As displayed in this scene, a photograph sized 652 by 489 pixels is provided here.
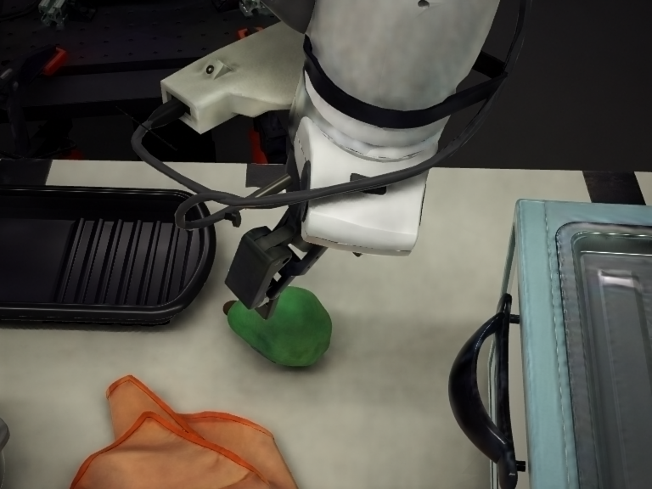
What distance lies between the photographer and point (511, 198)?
0.995 m

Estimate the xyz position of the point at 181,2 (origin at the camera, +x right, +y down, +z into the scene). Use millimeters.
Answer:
(-160, -266, 1172)

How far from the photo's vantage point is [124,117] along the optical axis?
91.84 inches

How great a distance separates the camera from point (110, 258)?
0.929 m

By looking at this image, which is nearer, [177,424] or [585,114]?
[177,424]

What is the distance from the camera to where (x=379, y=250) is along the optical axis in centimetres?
58.5

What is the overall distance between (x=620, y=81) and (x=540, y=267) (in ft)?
6.284

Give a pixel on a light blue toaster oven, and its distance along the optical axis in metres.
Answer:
[516, 441], 0.630 metres

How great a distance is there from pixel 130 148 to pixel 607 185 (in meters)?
1.434

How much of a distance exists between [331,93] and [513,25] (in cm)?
213.2

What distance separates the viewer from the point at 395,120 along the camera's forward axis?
1.851 feet

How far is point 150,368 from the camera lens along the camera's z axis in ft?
2.786

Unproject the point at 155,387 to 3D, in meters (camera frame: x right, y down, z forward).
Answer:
(-0.134, 0.112, 0.836)

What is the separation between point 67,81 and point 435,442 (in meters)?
0.554

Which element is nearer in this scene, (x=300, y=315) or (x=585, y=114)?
(x=300, y=315)

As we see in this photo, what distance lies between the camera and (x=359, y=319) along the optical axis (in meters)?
0.887

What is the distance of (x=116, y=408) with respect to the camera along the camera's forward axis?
807mm

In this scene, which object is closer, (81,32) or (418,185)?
(418,185)
